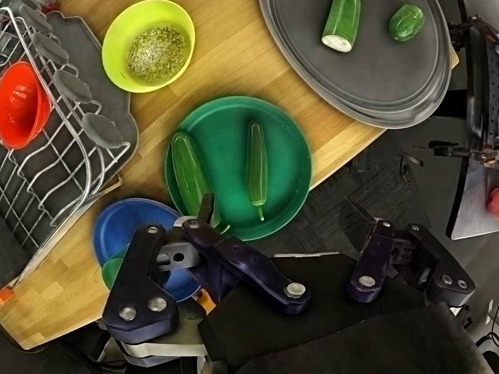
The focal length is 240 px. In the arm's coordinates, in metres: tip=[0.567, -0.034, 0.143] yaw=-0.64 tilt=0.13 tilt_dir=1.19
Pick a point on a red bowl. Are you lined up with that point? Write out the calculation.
Red bowl: at (18, 128)
Going straight down, the gripper lands at: (263, 167)
Error right in the image ≈ -0.336 m
Error up in the image ≈ 0.051 m
Image right, in the arm's axes = (cos(yaw), sin(yaw)) = (cos(-0.64), sin(-0.64)) = (0.802, -0.597)
Image up, in the arm's axes = (-sin(yaw), cos(yaw)) = (0.597, 0.802)
Move = error right × image right + error up × image up = -0.336 × (0.802, -0.597) + 0.051 × (0.597, 0.802) = (-0.239, 0.241) m
New position = tip + move = (0.567, -0.034) + (-0.239, 0.241) = (0.328, 0.207) m
Length of the move = √((-0.239)² + 0.241²) = 0.339 m
Lined up (within 0.02 m)? 0.339 ≥ 0.02, so no
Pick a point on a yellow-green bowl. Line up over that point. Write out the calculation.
Yellow-green bowl: at (128, 33)
Going straight down, the gripper lands at: (263, 167)
Error right in the image ≈ -0.183 m
Error up in the image ≈ 0.173 m
Image right, in the arm's axes = (cos(yaw), sin(yaw)) = (cos(-0.64), sin(-0.64)) = (0.802, -0.597)
Image up, in the arm's axes = (-sin(yaw), cos(yaw)) = (0.597, 0.802)
Move = error right × image right + error up × image up = -0.183 × (0.802, -0.597) + 0.173 × (0.597, 0.802) = (-0.043, 0.248) m
New position = tip + move = (0.567, -0.034) + (-0.043, 0.248) = (0.524, 0.214) m
Length of the move = √((-0.043)² + 0.248²) = 0.252 m
Lined up before the move (within 0.02 m)? 0.252 ≥ 0.02, so no
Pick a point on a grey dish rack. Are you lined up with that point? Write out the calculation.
Grey dish rack: at (106, 138)
Going straight down, the gripper lands at: (263, 167)
Error right in the image ≈ -0.143 m
Error up in the image ≈ 0.038 m
Image right, in the arm's axes = (cos(yaw), sin(yaw)) = (cos(-0.64), sin(-0.64)) = (0.802, -0.597)
Image up, in the arm's axes = (-sin(yaw), cos(yaw)) = (0.597, 0.802)
Move = error right × image right + error up × image up = -0.143 × (0.802, -0.597) + 0.038 × (0.597, 0.802) = (-0.092, 0.116) m
New position = tip + move = (0.567, -0.034) + (-0.092, 0.116) = (0.475, 0.082) m
Length of the move = √((-0.092)² + 0.116²) = 0.148 m
Lined up (within 0.02 m)? 0.148 ≥ 0.02, so no
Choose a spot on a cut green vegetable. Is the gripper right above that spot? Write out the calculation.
Cut green vegetable: at (346, 4)
Going straight down, the gripper lands at: (263, 167)
Error right in the image ≈ 0.098 m
Error up in the image ≈ 0.213 m
Image right, in the arm's axes = (cos(yaw), sin(yaw)) = (cos(-0.64), sin(-0.64)) = (0.802, -0.597)
Image up, in the arm's axes = (-sin(yaw), cos(yaw)) = (0.597, 0.802)
Move = error right × image right + error up × image up = 0.098 × (0.802, -0.597) + 0.213 × (0.597, 0.802) = (0.206, 0.112) m
New position = tip + move = (0.567, -0.034) + (0.206, 0.112) = (0.773, 0.078) m
Length of the move = √(0.206² + 0.112²) = 0.234 m
Lined up (within 0.02 m)? 0.234 ≥ 0.02, so no
